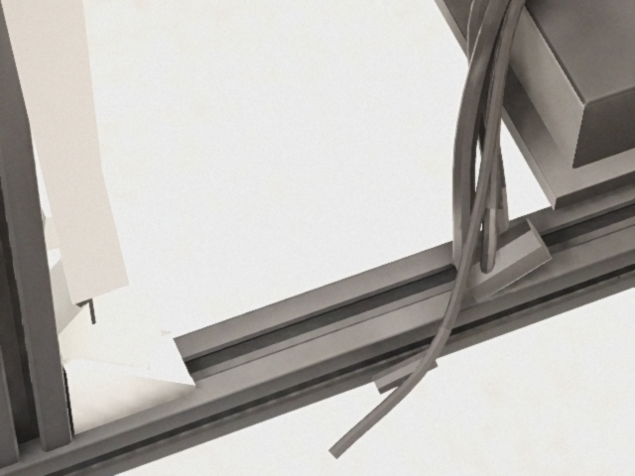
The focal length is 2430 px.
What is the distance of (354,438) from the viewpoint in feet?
1.884

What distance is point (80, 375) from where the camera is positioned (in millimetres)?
540

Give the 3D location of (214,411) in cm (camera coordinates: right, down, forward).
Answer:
(-2.4, 4.1, 57.1)

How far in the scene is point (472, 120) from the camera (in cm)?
57.3

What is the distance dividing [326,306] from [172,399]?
0.044m

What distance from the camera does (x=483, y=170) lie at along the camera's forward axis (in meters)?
0.570

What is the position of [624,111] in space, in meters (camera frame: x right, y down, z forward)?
(0.073, -0.030, 0.581)

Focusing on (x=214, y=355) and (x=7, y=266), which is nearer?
(x=7, y=266)

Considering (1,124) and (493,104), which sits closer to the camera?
(1,124)

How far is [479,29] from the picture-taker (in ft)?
1.902

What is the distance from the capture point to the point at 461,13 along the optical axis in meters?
0.619

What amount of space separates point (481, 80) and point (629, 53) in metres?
0.037

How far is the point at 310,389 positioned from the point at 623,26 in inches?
4.55

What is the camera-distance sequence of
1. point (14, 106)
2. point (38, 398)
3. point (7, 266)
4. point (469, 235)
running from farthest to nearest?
point (469, 235)
point (38, 398)
point (7, 266)
point (14, 106)

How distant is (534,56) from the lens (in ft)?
1.942

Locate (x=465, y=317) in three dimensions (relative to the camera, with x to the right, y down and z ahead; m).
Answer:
(0.036, 0.019, 0.584)

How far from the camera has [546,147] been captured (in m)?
0.597

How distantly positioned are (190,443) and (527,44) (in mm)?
127

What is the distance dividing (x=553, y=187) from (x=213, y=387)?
9.7 cm

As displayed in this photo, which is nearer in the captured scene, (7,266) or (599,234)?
(7,266)

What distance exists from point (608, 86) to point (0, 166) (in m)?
0.174

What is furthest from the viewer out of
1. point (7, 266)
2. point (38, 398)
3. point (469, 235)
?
point (469, 235)

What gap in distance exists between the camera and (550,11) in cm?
58.7
